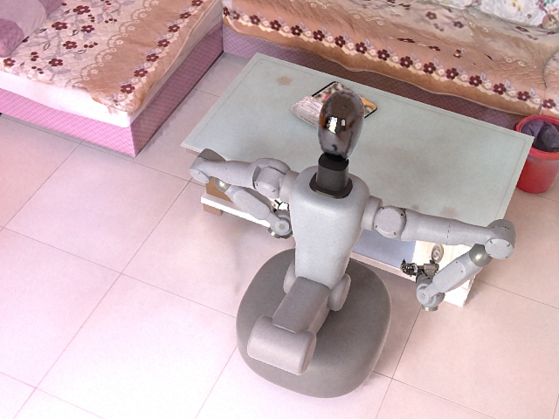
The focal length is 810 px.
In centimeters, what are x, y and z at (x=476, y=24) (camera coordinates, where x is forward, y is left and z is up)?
(399.1, -96.5, 90.5)

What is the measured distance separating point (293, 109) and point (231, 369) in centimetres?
111.2

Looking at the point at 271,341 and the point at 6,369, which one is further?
the point at 6,369

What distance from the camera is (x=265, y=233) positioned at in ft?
11.804

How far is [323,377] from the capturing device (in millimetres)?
2877

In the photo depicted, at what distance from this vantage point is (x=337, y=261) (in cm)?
278.1

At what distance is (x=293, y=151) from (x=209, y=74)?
3.994 feet

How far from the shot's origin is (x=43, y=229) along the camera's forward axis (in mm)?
3593

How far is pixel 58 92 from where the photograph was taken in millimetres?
3637

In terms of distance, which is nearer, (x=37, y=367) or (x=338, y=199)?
(x=338, y=199)

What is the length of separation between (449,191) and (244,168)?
862 millimetres

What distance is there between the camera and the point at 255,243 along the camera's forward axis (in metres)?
3.556

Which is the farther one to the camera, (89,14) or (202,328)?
(89,14)

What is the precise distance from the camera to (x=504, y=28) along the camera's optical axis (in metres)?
3.984

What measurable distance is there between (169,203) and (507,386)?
1649 millimetres

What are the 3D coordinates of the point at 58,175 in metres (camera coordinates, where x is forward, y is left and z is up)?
(3.820, 1.034, 0.162)

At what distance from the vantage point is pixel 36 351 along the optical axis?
316.9 centimetres

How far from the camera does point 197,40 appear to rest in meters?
4.049

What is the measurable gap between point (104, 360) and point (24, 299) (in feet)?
1.523

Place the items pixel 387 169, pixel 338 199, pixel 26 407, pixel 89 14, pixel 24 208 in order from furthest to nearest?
pixel 89 14
pixel 24 208
pixel 387 169
pixel 26 407
pixel 338 199

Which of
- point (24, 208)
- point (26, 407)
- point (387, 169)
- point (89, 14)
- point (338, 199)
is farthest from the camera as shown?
point (89, 14)

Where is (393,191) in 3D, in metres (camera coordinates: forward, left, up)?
(3.173, -0.444, 0.070)

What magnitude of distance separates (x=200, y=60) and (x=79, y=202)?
987mm
